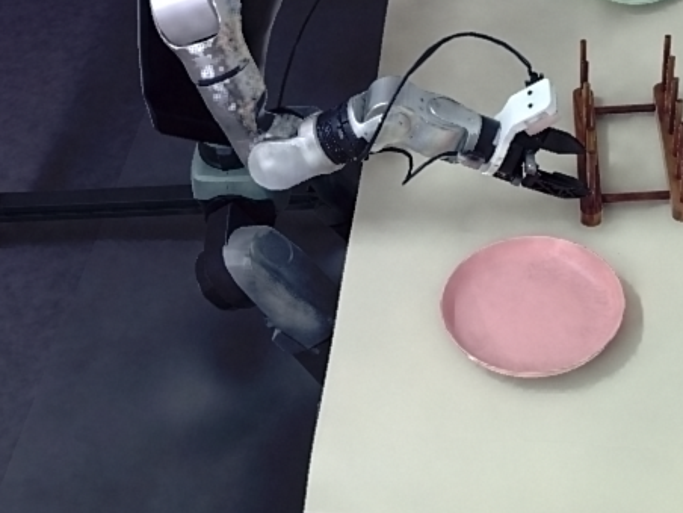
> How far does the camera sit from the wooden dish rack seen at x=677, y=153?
About 1.57m from the camera.
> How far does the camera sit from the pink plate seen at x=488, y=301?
About 1.51m from the camera.
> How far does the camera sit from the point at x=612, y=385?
About 1.42m from the camera.
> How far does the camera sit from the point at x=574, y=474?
About 1.35m from the camera.
